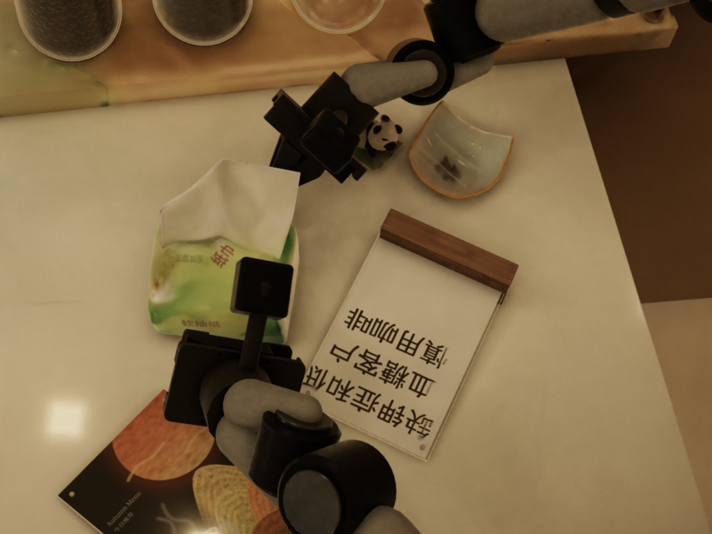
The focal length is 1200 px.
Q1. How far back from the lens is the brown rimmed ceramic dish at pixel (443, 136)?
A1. ~1203mm

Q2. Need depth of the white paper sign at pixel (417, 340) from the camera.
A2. ~1079mm

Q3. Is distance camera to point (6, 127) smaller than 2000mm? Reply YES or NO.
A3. YES

